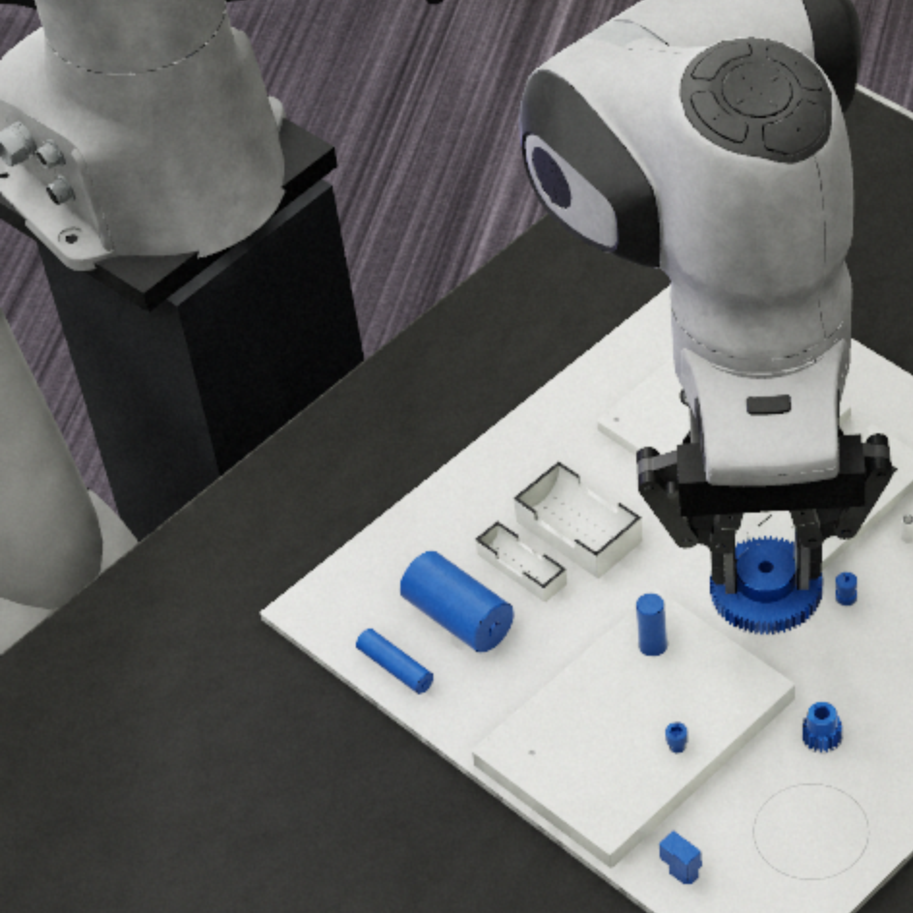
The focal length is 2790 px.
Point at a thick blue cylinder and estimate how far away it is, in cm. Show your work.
Position in the image: (467, 598)
Endpoints: (408, 566), (504, 636)
Span in pixels = sqrt((504 - 408)^2 + (636 - 566)^2) = 119 px
Real span ≈ 6.7 cm
Depth = focal length * real span / span in pixels = 2790 * 6.7 / 119 = 157.1 cm
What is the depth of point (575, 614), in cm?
158.5
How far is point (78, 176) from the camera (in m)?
1.73
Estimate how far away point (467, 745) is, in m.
1.53
